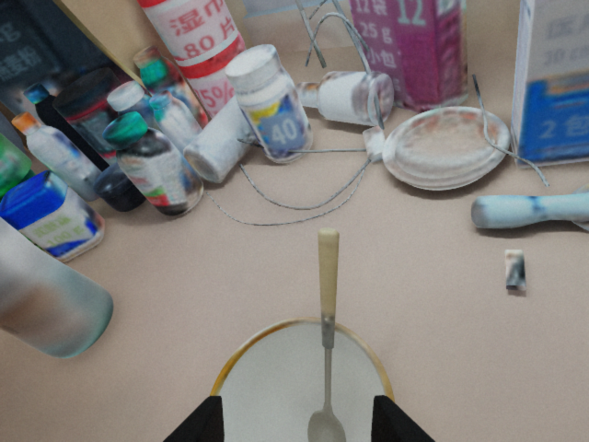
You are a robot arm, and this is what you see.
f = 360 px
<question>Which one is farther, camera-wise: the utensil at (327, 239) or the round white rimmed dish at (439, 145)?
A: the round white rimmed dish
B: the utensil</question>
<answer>A: the round white rimmed dish</answer>
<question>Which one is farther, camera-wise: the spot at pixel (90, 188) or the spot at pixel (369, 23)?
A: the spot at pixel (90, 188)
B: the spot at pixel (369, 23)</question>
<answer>A: the spot at pixel (90, 188)</answer>
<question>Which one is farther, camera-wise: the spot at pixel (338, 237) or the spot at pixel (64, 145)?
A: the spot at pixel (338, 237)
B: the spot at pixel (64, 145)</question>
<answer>B: the spot at pixel (64, 145)</answer>
